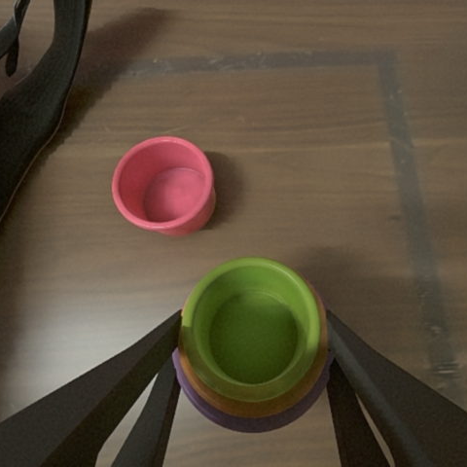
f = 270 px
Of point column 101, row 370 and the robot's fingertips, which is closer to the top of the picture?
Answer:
the robot's fingertips
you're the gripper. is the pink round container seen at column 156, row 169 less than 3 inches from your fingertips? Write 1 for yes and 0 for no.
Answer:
0
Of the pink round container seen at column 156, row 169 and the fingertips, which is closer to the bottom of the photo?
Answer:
the fingertips
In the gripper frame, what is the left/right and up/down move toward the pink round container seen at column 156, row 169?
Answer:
left 3.2 inches and up 1.4 inches
